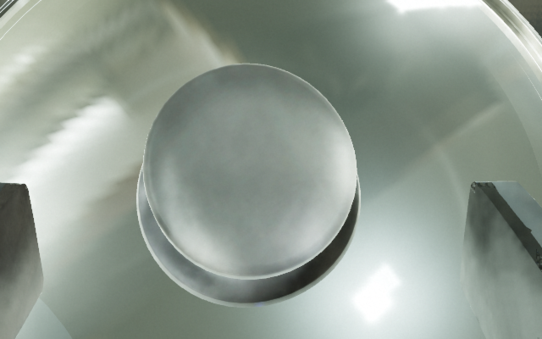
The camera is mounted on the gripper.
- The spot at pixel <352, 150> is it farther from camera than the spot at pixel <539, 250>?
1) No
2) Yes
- 2
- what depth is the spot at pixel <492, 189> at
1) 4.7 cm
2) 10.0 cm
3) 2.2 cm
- 2
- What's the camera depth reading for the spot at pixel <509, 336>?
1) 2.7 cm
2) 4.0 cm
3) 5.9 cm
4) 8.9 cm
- 4
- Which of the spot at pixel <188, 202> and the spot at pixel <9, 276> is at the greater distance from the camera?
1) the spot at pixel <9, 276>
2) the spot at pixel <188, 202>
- 2
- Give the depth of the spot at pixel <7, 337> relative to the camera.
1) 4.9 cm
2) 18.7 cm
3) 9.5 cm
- 3
